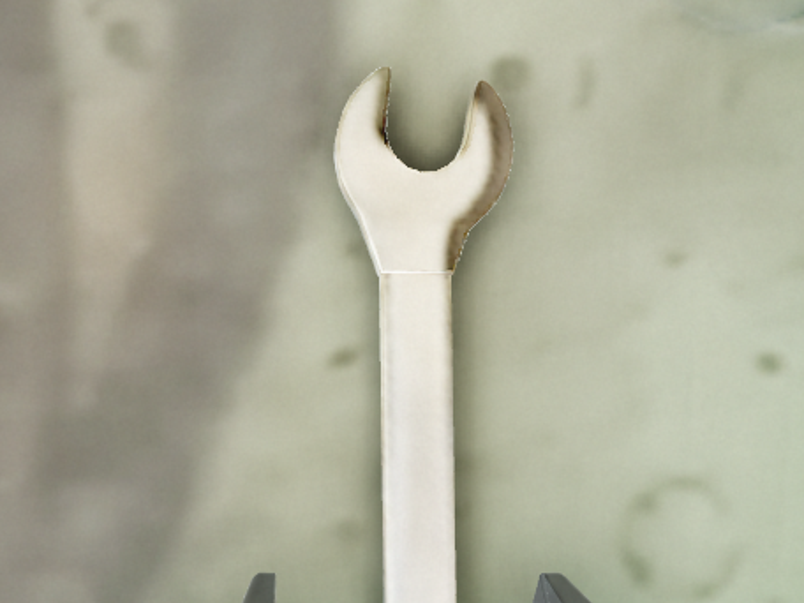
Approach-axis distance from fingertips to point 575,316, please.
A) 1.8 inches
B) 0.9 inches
A
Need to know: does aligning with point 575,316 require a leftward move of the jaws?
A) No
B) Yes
A
